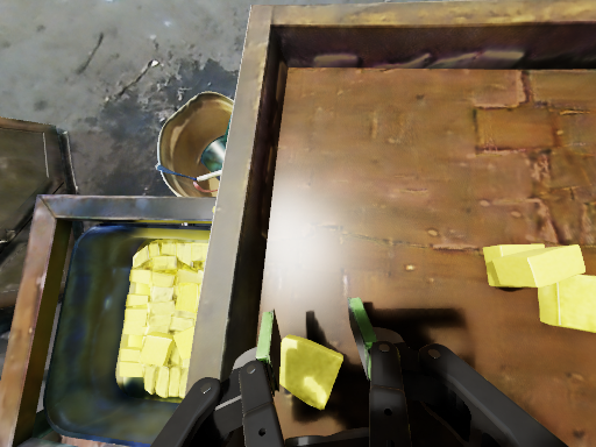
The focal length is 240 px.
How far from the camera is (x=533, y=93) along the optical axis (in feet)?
0.809

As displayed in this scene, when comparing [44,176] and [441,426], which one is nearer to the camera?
[441,426]

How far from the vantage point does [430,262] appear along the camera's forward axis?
0.222m

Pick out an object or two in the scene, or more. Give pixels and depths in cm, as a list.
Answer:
- yellow block (544, 271): 16.3 cm
- dark blue tub (100, 292): 36.3 cm

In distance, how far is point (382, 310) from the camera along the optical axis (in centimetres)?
21.9

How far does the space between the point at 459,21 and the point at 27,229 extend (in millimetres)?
1155

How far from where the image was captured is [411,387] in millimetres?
102

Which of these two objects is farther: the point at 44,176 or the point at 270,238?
the point at 44,176

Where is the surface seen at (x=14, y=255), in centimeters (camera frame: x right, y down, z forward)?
(-84.9, 9.6, 72.7)

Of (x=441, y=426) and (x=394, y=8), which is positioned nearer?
(x=441, y=426)

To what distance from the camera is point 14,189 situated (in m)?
0.770

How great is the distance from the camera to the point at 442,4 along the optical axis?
0.222 meters

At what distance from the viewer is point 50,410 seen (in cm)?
30.6

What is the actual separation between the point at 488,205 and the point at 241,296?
23.9 cm

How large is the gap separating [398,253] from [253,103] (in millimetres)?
194

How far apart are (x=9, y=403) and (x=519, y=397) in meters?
0.517

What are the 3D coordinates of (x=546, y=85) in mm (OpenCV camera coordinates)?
(253, -140, 247)

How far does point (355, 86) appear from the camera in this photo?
0.269 metres
